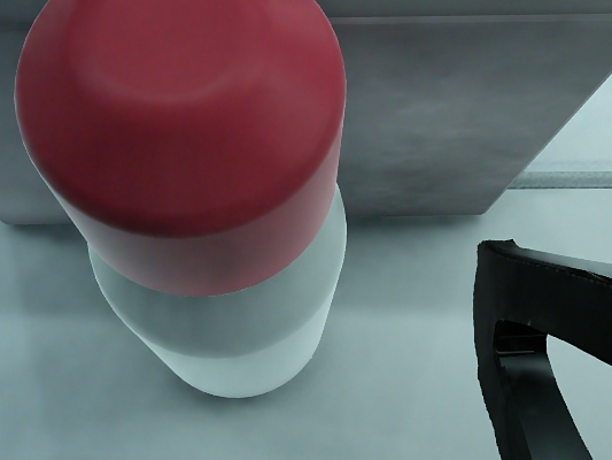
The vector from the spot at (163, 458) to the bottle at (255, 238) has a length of 153 millimetres.
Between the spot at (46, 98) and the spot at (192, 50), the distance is 21 millimetres.
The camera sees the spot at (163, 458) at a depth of 232 millimetres.
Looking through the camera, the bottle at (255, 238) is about 103 millimetres away.
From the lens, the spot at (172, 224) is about 93 millimetres away.
